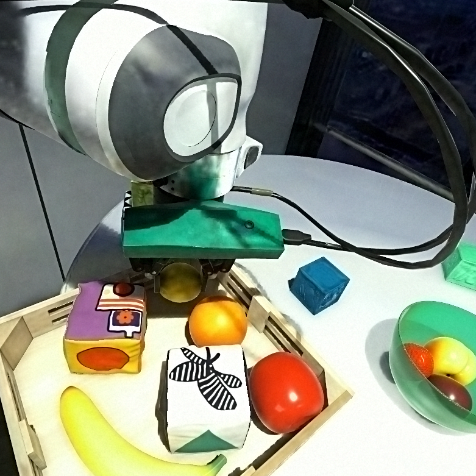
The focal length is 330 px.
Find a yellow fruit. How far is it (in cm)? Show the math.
Position in the image: (180, 281)
Opposite edges: (180, 262), (180, 302)
Apparent size = 302 - 262 = 40 px
True size ≈ 5.2 cm
Depth = focal length * true size / apparent size = 330 * 5.2 / 40 = 42.9 cm
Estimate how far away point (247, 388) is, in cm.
31.0
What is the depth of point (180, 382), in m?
0.307
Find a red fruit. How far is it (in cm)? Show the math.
Position in the image: (283, 409)
Opposite edges: (253, 406), (315, 375)
Apparent size = sqrt((315 - 253)^2 + (406 - 375)^2) = 69 px
True size ≈ 7.2 cm
Depth = focal length * true size / apparent size = 330 * 7.2 / 69 = 34.4 cm
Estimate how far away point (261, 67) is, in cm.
108.8
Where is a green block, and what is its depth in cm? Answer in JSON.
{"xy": [462, 263], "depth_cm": 55.1}
